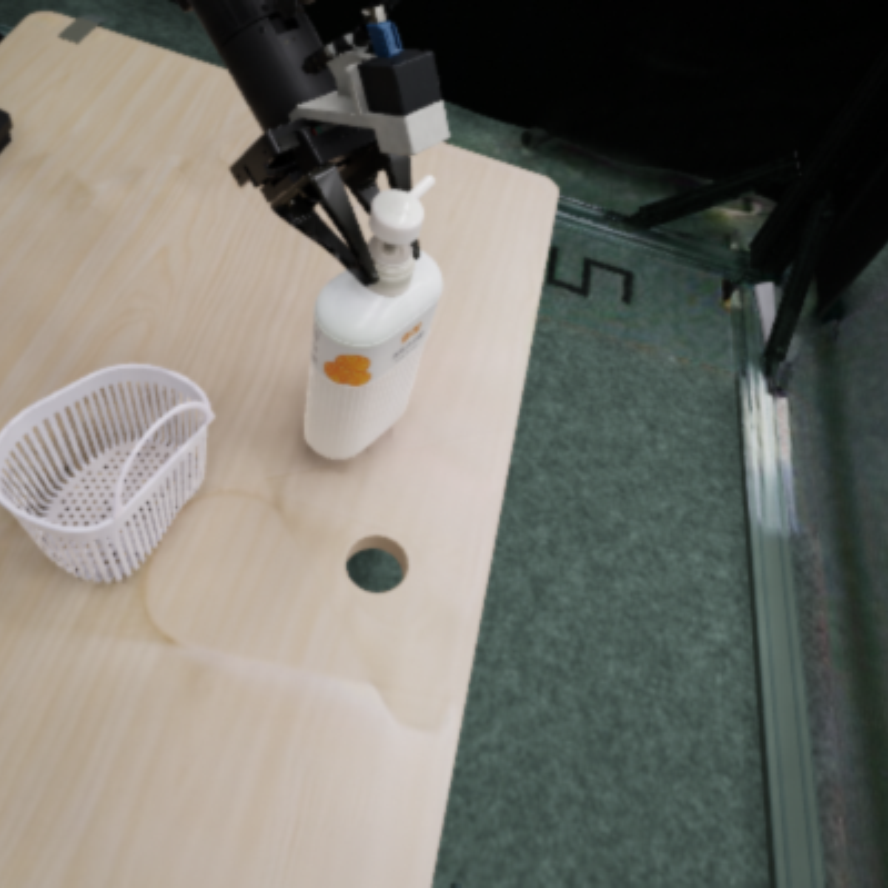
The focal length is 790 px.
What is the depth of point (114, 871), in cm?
48.1
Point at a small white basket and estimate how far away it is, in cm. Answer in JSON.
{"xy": [138, 500], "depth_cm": 51.8}
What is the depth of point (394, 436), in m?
0.698
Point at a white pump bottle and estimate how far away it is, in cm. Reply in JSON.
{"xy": [360, 369], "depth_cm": 54.1}
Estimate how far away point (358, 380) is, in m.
0.552
